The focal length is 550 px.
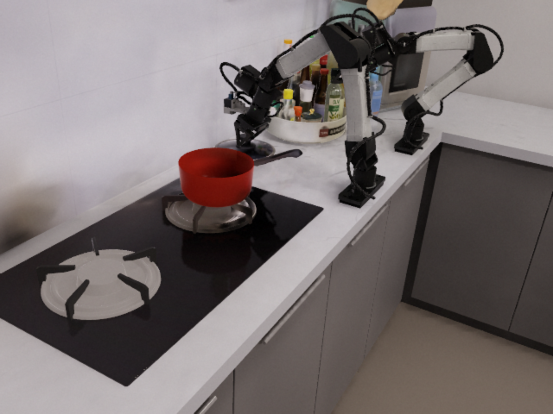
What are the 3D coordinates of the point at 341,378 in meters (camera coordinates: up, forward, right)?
(-0.579, 1.849, 0.220)

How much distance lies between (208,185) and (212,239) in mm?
128

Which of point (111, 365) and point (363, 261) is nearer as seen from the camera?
point (111, 365)

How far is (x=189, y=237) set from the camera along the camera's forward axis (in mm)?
1293

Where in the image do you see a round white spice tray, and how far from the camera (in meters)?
(321, 134), 1.842 meters

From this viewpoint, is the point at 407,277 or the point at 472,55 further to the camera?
the point at 407,277

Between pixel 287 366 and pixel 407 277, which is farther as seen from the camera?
pixel 407 277

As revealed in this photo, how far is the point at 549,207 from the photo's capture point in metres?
2.00

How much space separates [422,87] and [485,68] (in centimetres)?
60.6

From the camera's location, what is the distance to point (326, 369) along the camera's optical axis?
1.64 metres

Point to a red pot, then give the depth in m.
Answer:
[209,180], 1.276 m

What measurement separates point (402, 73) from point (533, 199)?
70.4 centimetres

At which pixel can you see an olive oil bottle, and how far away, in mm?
(334, 92), 1823 mm

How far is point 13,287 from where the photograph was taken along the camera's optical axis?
42.99 inches

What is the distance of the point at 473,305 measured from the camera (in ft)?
7.58

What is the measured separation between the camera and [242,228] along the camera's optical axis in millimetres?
1344

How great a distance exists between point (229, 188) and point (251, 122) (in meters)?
0.39

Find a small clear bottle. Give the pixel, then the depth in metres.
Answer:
(287,109), 1.823 metres

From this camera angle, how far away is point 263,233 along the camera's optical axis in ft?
4.36

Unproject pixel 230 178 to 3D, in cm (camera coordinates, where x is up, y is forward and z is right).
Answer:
(6.6, 128.3, -10.8)

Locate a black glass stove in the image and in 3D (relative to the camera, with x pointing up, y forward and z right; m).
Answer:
(216, 257), at (-0.113, 1.224, -0.134)

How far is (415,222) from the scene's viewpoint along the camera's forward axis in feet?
7.27

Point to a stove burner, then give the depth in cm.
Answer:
(165, 200), 138.7 cm
